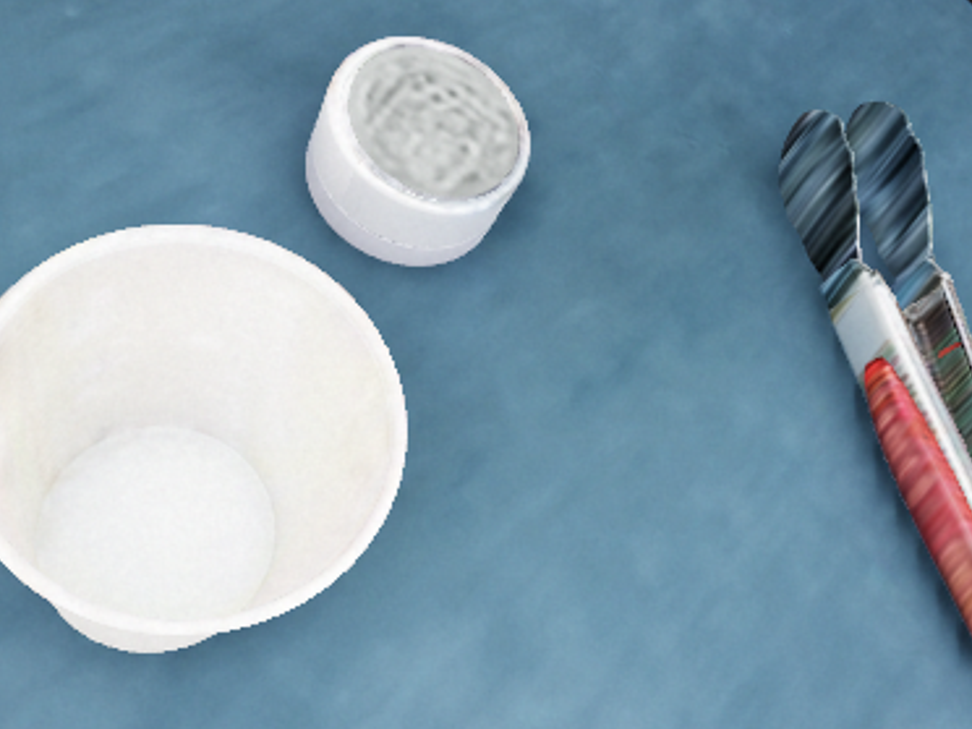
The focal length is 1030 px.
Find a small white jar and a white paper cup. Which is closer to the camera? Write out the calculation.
Small white jar: pixel (440, 150), depth ~ 29.1 cm
White paper cup: pixel (236, 479), depth ~ 25.7 cm
Depths: 25.7 < 29.1
Answer: white paper cup
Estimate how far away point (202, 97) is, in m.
0.31
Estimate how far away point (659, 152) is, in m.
0.37
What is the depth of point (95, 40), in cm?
30.0
